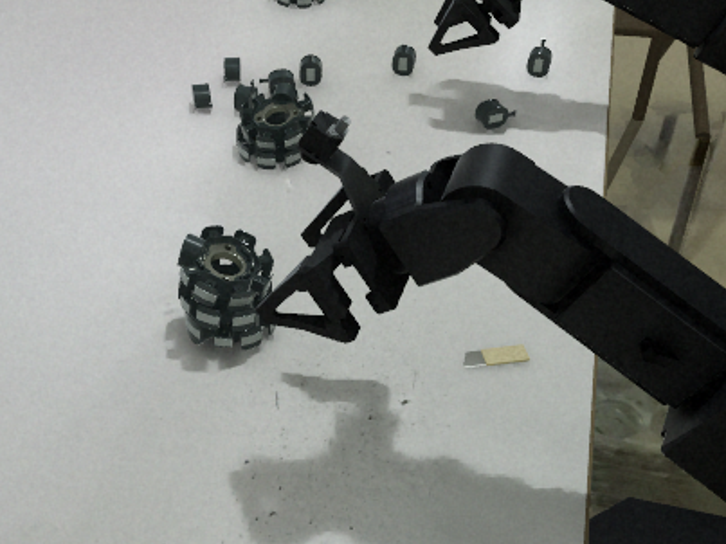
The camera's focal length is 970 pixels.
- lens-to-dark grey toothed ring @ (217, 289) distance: 33.1 in.
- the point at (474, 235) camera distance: 25.4 in.
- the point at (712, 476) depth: 25.8 in.
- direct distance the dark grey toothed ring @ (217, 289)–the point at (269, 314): 5.3 in.
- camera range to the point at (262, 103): 43.6 in.
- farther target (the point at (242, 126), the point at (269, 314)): The point at (242, 126).
